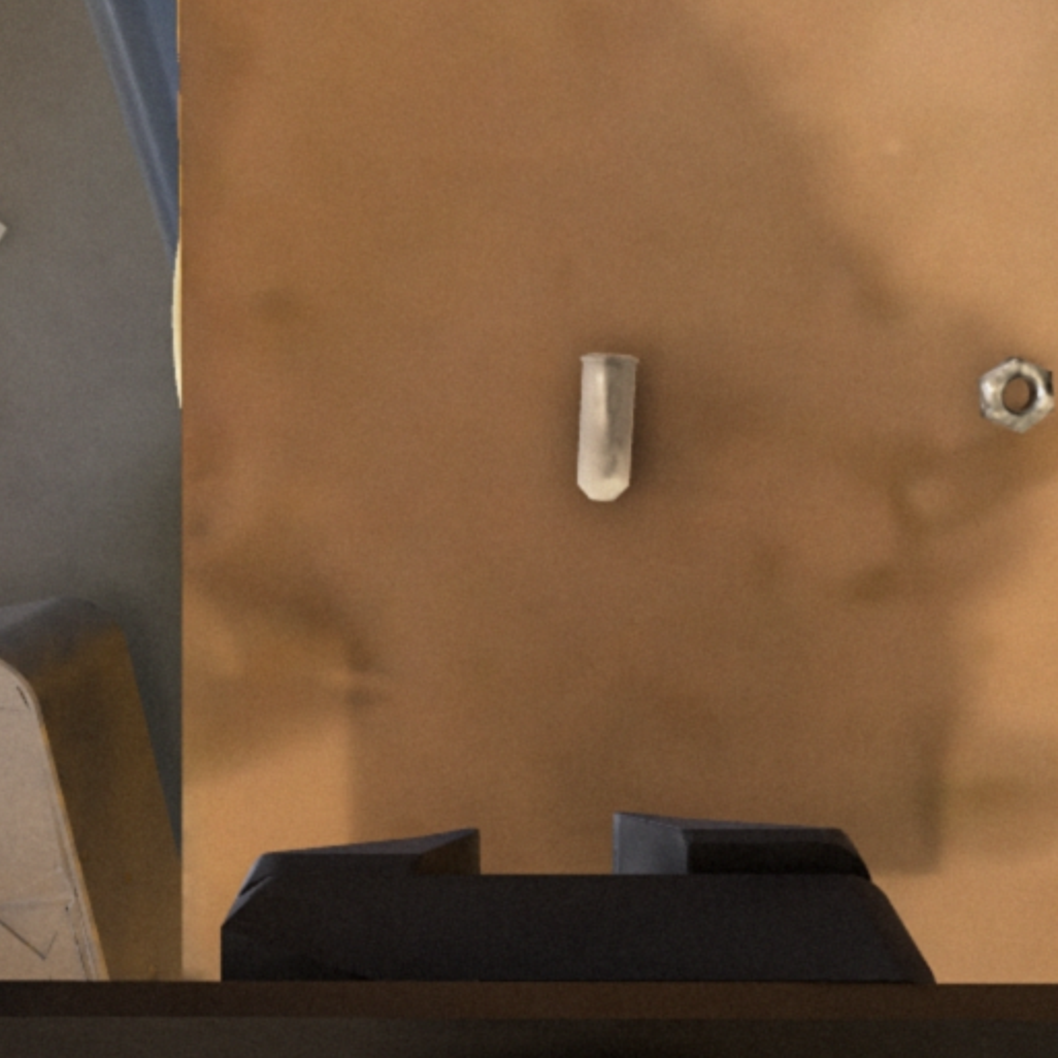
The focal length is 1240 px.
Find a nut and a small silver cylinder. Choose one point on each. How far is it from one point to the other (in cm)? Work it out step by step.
Nut: at (997, 407), depth ~ 21.8 cm
Small silver cylinder: at (594, 421), depth ~ 21.4 cm
Difference across the image ~ 7.1 cm
Depth difference = 21.8 - 21.4 = 0.4 cm
Distance = sqrt(difference across the image**2 + depth difference**2) = sqrt(7.1**2 + 0.4**2) = 7.1 cm
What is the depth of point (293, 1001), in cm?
10.8
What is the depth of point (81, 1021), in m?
0.11
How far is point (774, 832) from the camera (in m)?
0.14
